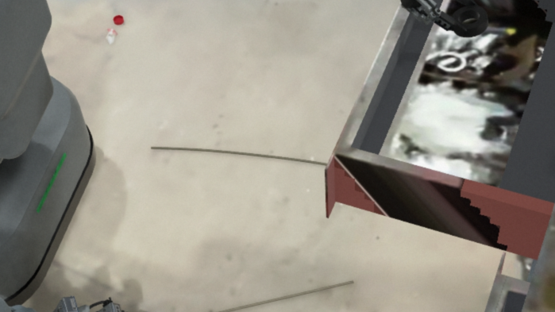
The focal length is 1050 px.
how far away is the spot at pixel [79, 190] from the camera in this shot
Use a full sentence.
In camera coordinates, the spot at pixel [79, 190] has a depth of 2.45 m.

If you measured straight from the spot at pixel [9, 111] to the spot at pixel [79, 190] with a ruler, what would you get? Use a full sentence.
Measured point to point, the spot at pixel [9, 111] and the spot at pixel [79, 190] are 0.51 m apart.

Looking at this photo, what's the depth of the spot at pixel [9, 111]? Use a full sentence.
The photo places the spot at pixel [9, 111] at a depth of 1.97 m.

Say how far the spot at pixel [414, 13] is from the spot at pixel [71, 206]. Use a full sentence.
The estimated distance from the spot at pixel [71, 206] to the spot at pixel [414, 13] is 1.07 m.

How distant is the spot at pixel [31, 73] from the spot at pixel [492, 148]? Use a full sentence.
The spot at pixel [492, 148] and the spot at pixel [31, 73] sit about 0.92 m from each other.

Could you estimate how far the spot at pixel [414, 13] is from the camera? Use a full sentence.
In this image, the depth of the spot at pixel [414, 13] is roughly 1.68 m.

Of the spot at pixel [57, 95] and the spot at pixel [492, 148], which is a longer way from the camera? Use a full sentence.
For the spot at pixel [57, 95] versus the spot at pixel [492, 148], the deeper object is the spot at pixel [57, 95].

